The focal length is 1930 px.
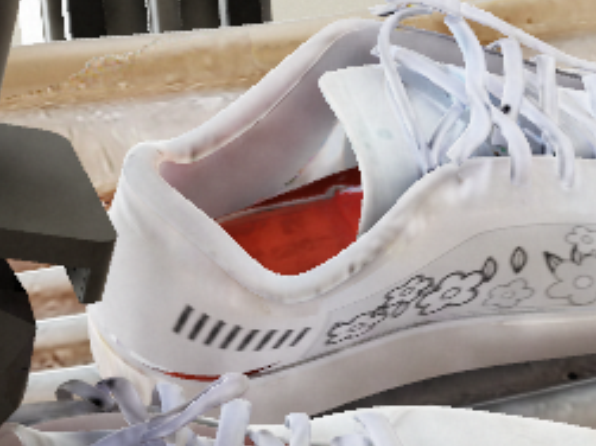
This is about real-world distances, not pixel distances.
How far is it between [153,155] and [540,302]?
10.9 cm

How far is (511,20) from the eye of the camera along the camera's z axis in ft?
2.091

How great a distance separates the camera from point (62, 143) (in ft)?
1.361

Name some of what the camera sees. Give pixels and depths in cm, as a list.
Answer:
- white sneaker [255, 238]: 53.1 cm

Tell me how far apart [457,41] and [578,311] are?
0.262 feet

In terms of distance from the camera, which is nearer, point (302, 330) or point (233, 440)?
point (233, 440)

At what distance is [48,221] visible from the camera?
0.366 metres

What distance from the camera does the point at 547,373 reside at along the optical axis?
0.530 meters

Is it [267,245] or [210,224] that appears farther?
[267,245]

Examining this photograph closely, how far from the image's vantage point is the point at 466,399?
52.4 centimetres

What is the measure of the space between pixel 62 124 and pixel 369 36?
4.66 inches

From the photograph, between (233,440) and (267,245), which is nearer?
(233,440)

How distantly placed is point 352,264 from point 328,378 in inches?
1.52

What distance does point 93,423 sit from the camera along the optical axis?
43.5cm

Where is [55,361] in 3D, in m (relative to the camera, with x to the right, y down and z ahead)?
(-0.066, 0.038, 0.533)

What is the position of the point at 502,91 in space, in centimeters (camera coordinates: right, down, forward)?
(5.4, -3.5, 51.2)

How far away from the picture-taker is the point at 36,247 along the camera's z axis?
0.360 meters

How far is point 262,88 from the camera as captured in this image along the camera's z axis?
0.517 meters
